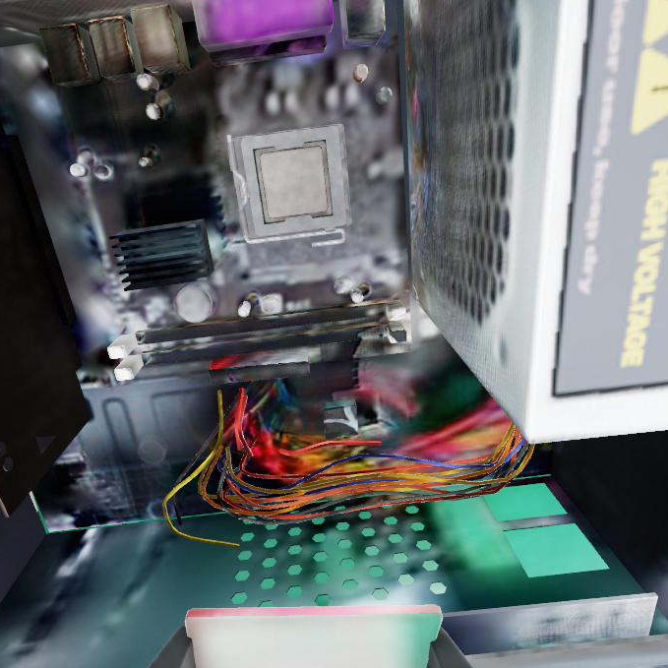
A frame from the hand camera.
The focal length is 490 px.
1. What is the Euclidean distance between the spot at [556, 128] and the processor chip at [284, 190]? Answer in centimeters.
15.2
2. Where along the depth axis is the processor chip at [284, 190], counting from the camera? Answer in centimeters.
24.4
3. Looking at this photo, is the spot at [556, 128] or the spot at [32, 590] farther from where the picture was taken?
spot at [32, 590]
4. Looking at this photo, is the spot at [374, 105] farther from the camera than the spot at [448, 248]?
Yes
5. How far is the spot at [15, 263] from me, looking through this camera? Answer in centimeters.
21.8
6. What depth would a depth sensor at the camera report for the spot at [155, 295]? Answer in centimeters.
26.0
